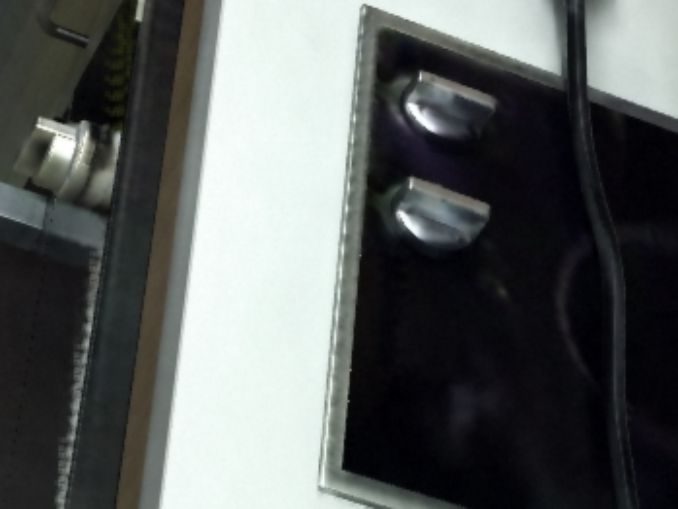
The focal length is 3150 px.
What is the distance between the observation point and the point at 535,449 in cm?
141.5

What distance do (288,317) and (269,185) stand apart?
7.7 cm

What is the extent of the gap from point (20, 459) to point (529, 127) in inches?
12.21

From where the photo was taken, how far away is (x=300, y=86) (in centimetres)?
150.7

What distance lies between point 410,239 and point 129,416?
0.166 m

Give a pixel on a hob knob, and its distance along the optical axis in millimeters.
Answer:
[449, 232], 1466 millimeters

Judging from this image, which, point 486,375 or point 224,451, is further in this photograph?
point 486,375

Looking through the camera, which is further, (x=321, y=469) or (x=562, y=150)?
(x=562, y=150)

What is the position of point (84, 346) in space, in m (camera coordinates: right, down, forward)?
(-0.125, 0.045, 1.544)

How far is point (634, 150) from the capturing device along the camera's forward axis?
1573mm

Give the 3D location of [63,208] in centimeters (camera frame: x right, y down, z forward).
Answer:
(-15.1, -2.5, 172.0)

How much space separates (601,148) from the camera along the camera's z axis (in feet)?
5.129

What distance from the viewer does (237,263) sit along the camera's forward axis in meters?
1.417

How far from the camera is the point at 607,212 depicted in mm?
1509

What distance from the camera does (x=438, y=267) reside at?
1.462 metres

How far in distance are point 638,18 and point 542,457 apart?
326 mm

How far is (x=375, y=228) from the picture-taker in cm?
146.1

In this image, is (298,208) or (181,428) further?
(298,208)
